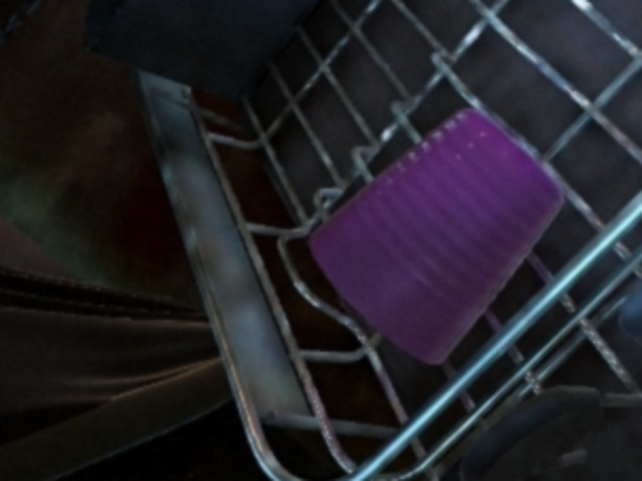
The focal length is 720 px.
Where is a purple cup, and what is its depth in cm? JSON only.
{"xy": [492, 202], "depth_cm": 26.4}
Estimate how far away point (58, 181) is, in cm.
77.8
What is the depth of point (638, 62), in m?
0.307
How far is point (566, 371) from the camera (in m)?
0.316
